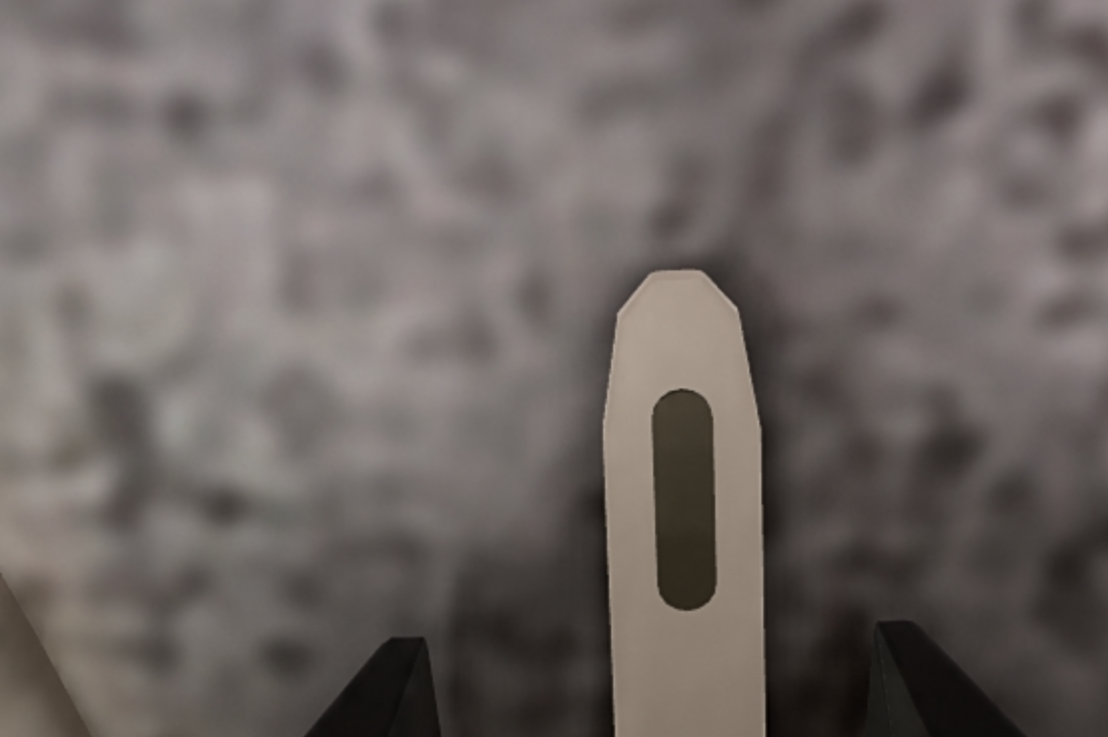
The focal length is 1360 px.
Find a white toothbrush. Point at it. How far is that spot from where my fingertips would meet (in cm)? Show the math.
Where the fingertips would meet: at (652, 685), depth ≈ 10.9 cm
White toothbrush: at (690, 537), depth ≈ 10.3 cm
Ahead = object depth - fingertip depth = 10.3 - 10.9 = -0.6 cm
Right of the fingertips ≈ 0.3 cm
Down from the fingertips ≈ -1.3 cm
Distance = sqrt(ahead^2 + right^2 + down^2) = sqrt((-0.6)^2 + 0.3^2 + (-1.3)^2) = 1.5 cm
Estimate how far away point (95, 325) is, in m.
0.106
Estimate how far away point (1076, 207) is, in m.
0.107
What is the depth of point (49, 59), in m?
0.101
